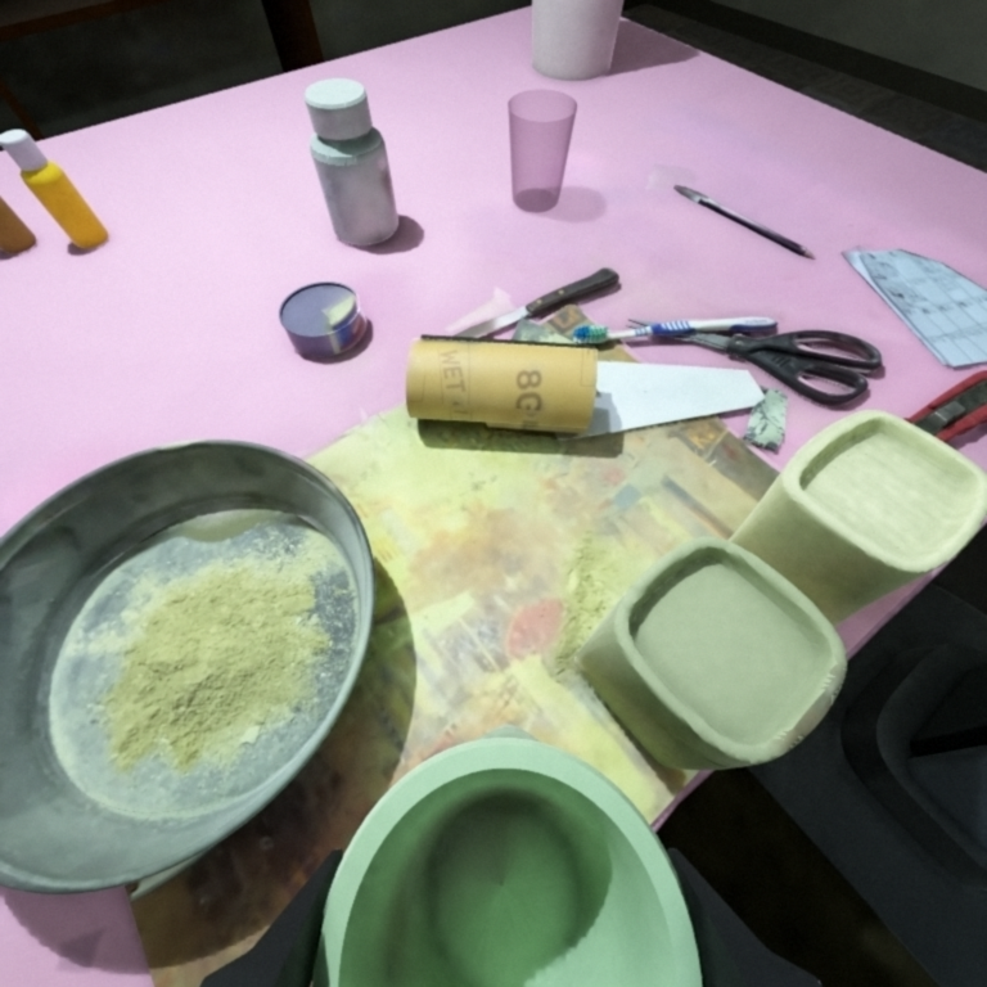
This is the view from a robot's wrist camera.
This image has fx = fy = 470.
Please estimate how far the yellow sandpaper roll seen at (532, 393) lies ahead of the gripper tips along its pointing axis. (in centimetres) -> 21.8 cm
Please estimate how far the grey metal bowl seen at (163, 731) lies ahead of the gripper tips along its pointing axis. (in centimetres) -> 13.3 cm
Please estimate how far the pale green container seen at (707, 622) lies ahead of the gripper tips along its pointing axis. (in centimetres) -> 9.2 cm
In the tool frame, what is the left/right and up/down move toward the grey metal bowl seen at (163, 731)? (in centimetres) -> left by 18.4 cm; down by 5.7 cm
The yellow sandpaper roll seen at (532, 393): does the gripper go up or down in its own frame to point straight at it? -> up
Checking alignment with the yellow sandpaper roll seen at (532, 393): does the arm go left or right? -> right
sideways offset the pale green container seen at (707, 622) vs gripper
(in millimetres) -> right by 92 mm
